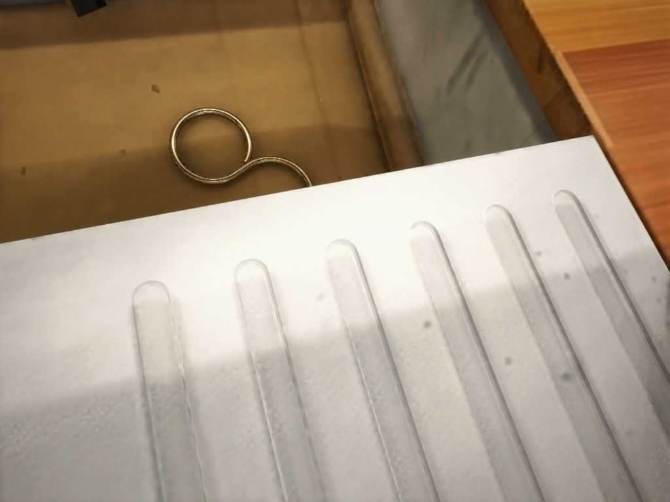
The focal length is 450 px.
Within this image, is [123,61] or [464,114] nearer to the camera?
[464,114]

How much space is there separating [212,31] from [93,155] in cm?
7.9

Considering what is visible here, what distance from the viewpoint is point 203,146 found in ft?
0.658

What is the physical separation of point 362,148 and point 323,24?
0.066 meters

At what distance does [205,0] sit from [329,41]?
0.198ft

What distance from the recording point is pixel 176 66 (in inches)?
8.05

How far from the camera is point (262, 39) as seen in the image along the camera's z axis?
216mm

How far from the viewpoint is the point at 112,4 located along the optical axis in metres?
0.201

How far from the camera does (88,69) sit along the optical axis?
0.642ft

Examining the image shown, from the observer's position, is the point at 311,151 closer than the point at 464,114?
No

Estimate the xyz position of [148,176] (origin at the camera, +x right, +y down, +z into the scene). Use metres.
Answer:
(-0.079, -0.031, 0.192)

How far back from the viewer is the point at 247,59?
0.213 m

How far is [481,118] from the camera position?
6.32 inches

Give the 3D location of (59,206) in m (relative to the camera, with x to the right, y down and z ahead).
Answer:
(-0.110, -0.018, 0.181)

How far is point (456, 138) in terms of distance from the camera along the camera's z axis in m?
0.178

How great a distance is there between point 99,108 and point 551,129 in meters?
0.176
